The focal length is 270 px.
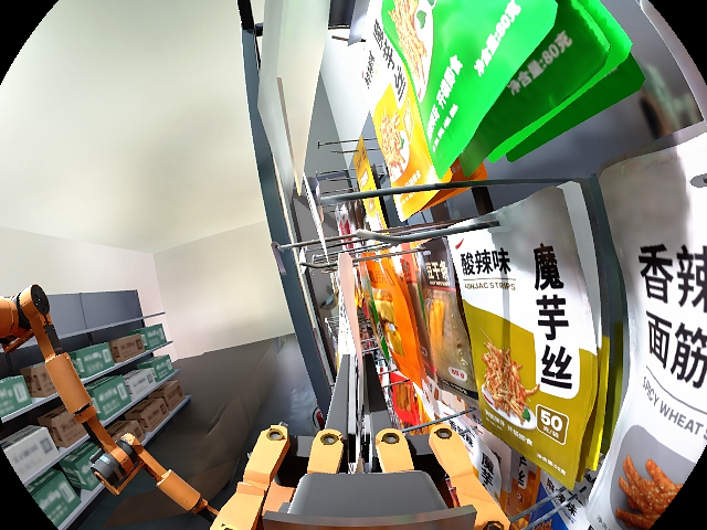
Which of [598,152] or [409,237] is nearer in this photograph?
[409,237]

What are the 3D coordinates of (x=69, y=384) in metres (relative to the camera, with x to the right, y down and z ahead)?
(-0.552, 0.233, 0.283)

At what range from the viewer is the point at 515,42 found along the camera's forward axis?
0.203 ft

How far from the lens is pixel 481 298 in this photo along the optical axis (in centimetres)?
24.8

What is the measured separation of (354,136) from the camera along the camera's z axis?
1.380 meters

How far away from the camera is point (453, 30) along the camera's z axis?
0.089 meters

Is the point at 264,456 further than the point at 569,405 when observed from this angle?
No

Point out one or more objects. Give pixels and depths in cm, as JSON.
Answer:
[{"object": "orange snack packet", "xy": [392, 304], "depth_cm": 45.6}]

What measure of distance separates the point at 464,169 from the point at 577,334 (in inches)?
6.17

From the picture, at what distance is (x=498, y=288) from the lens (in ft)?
0.732

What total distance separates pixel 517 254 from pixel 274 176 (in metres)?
0.374

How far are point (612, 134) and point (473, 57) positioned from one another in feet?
0.959

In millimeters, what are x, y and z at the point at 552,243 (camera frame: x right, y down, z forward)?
(126, -14, 141)

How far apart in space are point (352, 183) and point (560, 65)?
1.651 meters

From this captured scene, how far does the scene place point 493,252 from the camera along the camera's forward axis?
0.220m

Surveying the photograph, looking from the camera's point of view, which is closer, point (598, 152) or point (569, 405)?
point (569, 405)

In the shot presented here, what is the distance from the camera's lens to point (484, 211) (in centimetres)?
49.4

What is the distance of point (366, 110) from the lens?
1079mm
